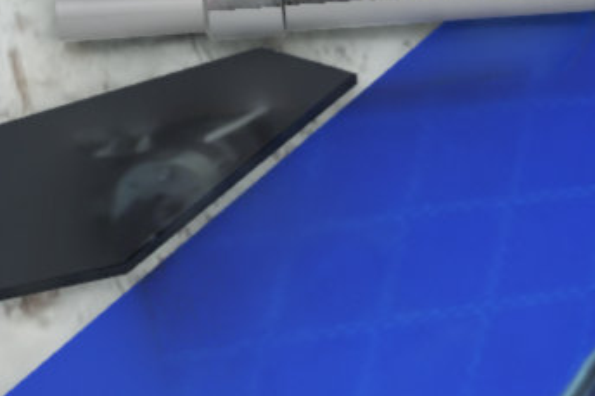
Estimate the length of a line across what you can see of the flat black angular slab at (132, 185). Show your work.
Actual size ≈ 4.4 cm
Opposite edges: (105, 93), (152, 252)
Apparent size = √((152 - 105)² + (252 - 93)²) = 166 px
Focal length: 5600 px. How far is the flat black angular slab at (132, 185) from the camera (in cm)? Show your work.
Distance = focal length × actual size / apparent size = 5600 × 4.4 / 166 = 148.4 cm
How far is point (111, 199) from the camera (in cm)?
142.7
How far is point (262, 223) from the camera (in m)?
1.43
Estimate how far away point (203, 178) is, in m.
1.43
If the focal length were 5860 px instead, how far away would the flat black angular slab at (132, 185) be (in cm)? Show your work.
Distance = focal length × actual size / apparent size = 5860 × 4.4 / 166 = 155.3 cm
